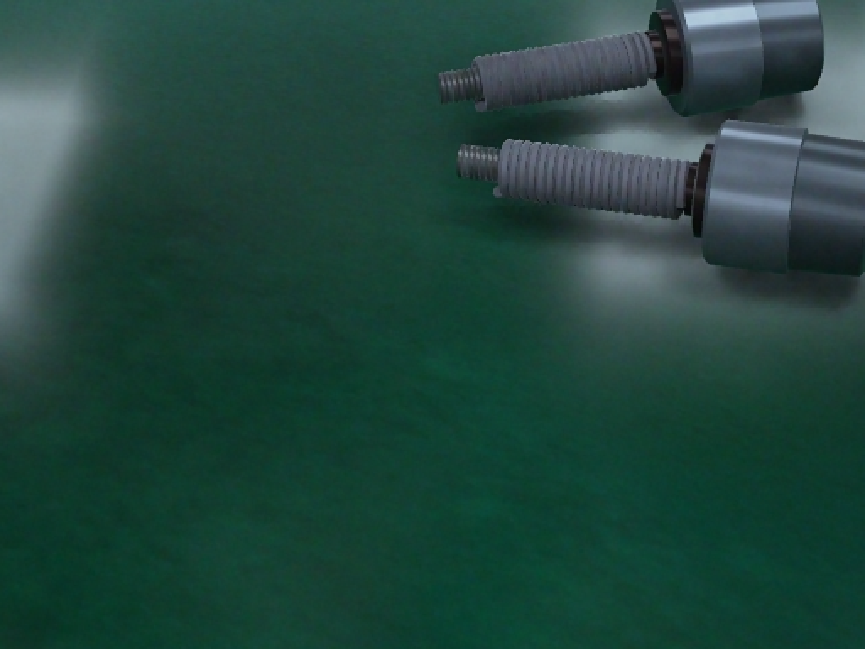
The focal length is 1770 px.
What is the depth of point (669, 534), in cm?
33.7
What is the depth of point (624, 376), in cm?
37.1
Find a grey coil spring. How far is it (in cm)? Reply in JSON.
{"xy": [629, 185], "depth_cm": 38.9}
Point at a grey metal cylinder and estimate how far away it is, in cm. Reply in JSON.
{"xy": [783, 198], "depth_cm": 37.0}
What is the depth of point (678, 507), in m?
0.34
